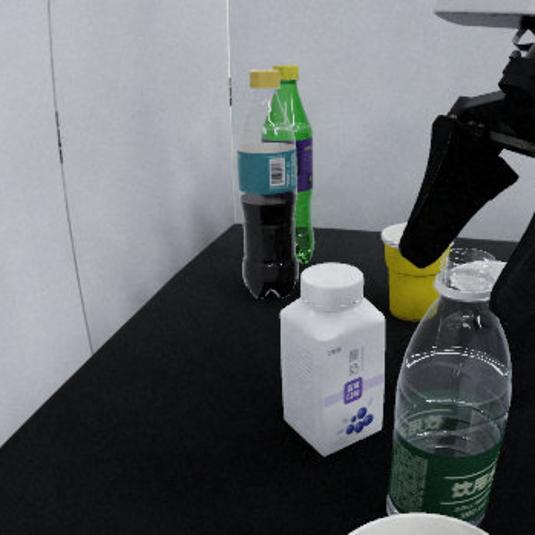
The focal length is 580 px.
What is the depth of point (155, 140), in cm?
62.2
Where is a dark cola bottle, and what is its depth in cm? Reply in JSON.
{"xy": [267, 120], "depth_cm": 56.2}
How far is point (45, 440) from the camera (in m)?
0.397
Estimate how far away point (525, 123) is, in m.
0.269
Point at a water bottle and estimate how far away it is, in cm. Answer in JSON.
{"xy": [454, 388], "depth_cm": 26.1}
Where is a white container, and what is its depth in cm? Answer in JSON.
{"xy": [351, 354], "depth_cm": 37.3}
